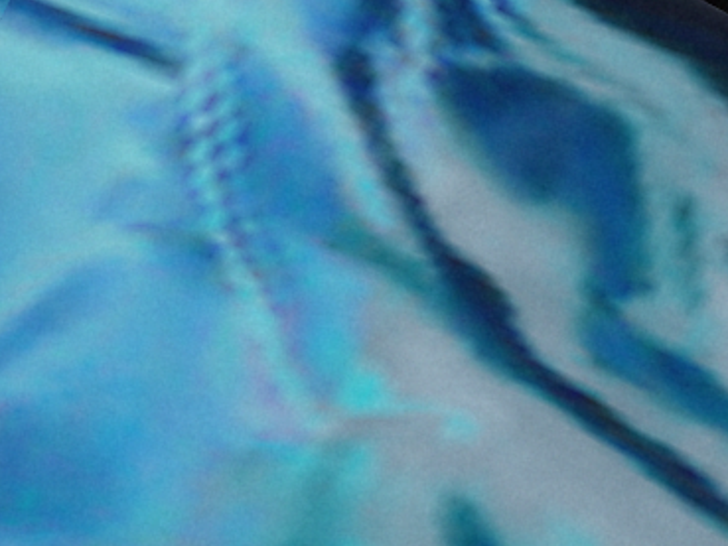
The spot at [28, 336] has a depth from the camera of 595 mm.
In camera coordinates, the spot at [174, 385] has a depth of 589 mm.
In this image, the depth of the spot at [387, 440] is roughly 576 mm.
The spot at [28, 119] appears at a camera distance of 620 mm.
In this image, the depth of the spot at [32, 521] is roughly 575 mm.
In camera coordinates, the spot at [219, 36] has a depth of 622 mm.
The spot at [436, 481] is at a depth of 571 mm.
